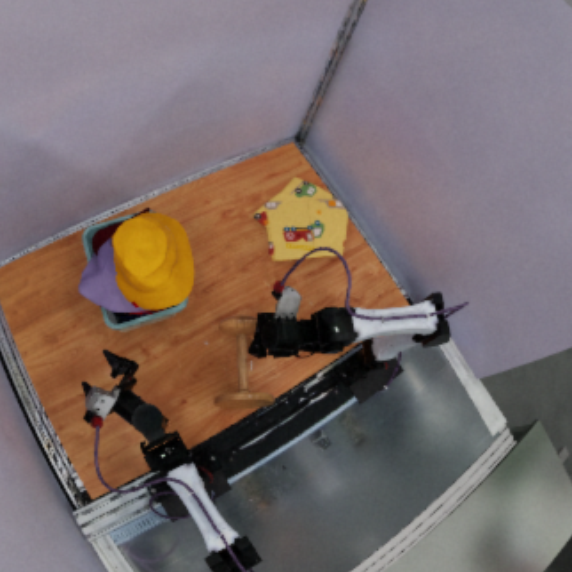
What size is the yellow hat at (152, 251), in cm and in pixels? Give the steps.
Real size ≈ 22.6 cm
Endpoints: (149, 213), (158, 308)
Size in pixels = √((158 − 149)² + (308 − 213)²) = 95 px
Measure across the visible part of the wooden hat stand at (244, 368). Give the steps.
Real size ≈ 23.9 cm
Endpoints: (244, 314), (244, 408)
Size in pixels = 408 − 314 = 94 px
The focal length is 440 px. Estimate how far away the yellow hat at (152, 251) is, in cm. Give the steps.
Depth = focal length × real size ÷ size in pixels = 440 × 22.6 ÷ 95 = 104.7 cm
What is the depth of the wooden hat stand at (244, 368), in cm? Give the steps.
Depth = focal length × real size ÷ size in pixels = 440 × 23.9 ÷ 94 = 111.9 cm
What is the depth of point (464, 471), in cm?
114.9
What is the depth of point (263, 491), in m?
1.031
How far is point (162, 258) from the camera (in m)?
0.969
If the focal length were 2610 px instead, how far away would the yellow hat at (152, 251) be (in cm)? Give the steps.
Depth = focal length × real size ÷ size in pixels = 2610 × 22.6 ÷ 95 = 620.9 cm
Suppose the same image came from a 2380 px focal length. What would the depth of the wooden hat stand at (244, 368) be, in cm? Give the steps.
Depth = focal length × real size ÷ size in pixels = 2380 × 23.9 ÷ 94 = 605.1 cm
